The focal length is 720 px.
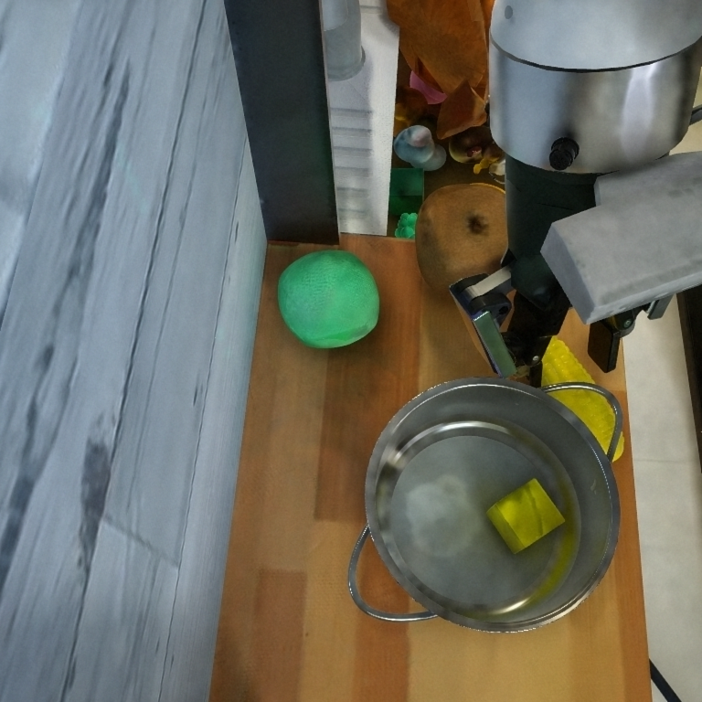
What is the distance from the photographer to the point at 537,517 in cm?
41.3

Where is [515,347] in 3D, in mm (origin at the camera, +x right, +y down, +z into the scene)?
(95, -2, 419)

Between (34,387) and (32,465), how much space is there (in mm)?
18

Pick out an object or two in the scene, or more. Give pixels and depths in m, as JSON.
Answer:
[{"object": "steel pot", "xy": [438, 494], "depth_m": 0.447}, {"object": "light blue toy", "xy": [433, 158], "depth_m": 0.637}, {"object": "green round toy", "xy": [330, 292], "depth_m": 0.435}]

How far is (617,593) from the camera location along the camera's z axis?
42.8 centimetres

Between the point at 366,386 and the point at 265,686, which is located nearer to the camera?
the point at 265,686

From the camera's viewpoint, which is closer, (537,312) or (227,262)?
(227,262)

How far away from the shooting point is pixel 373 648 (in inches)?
16.32

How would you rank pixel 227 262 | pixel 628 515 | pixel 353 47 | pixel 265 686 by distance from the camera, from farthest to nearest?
pixel 353 47
pixel 628 515
pixel 265 686
pixel 227 262

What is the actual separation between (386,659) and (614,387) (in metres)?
0.226

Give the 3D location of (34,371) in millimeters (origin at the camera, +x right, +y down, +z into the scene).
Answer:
(-72, 5, 165)

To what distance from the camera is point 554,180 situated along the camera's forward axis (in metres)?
0.326

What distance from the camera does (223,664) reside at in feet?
1.345

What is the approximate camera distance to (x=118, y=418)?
0.223 meters

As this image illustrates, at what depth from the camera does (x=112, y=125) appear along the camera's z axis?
202 millimetres

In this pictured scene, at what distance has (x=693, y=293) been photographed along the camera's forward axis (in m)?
1.119

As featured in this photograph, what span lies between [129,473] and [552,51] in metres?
0.220

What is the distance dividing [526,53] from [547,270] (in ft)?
0.406
